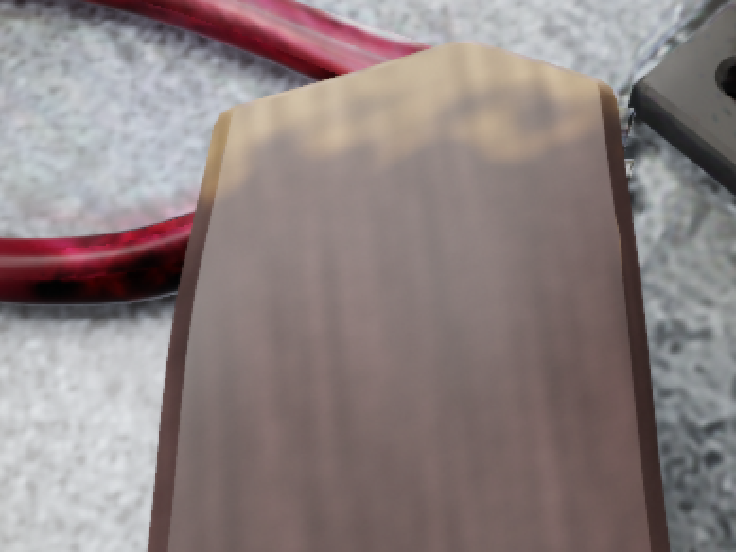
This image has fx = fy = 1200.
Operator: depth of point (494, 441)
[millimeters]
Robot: 149 millimeters.
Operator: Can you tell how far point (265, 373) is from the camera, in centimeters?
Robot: 15.3 centimeters.
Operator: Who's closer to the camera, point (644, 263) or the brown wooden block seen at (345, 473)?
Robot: The brown wooden block seen at (345, 473).
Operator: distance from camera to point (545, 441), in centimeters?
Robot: 14.8 centimeters.
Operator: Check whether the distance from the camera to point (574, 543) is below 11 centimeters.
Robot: No.
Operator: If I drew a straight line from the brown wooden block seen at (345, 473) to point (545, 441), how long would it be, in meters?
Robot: 0.025 meters.
